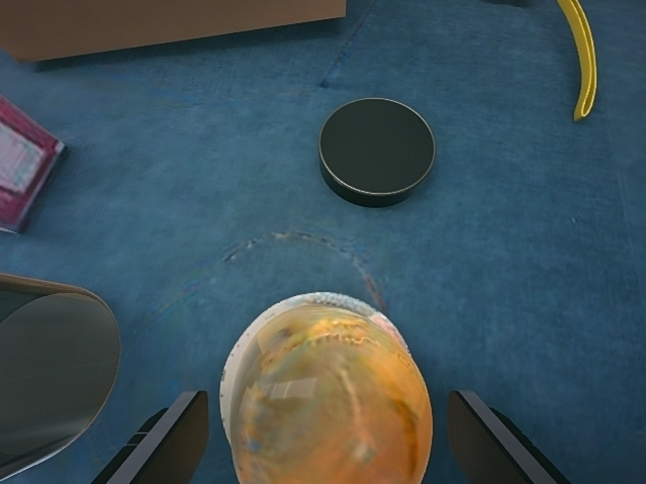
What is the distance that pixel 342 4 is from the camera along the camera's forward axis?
18.2 centimetres

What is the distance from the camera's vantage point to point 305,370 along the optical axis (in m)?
0.079

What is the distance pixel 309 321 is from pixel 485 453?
0.200 ft

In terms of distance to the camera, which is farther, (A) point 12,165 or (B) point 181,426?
(A) point 12,165

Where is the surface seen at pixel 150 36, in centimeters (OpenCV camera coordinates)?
(-11.7, -14.0, 18.1)

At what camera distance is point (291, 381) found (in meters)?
0.078

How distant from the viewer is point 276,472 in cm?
7.1

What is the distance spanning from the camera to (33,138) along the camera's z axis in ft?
0.492

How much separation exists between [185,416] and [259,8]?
0.747ft

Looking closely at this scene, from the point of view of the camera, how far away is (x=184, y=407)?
8.3cm

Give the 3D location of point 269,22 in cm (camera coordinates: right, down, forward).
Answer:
(-3.7, -15.3, 18.5)

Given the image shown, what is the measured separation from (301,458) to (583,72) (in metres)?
0.268

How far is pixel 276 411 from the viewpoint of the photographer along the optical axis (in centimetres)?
7.5

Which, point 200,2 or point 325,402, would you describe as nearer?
point 325,402

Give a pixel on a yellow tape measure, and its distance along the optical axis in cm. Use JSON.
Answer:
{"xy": [583, 30], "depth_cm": 17.6}

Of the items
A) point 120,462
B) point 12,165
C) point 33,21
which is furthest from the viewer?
point 33,21

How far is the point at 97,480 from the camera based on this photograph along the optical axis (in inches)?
2.49
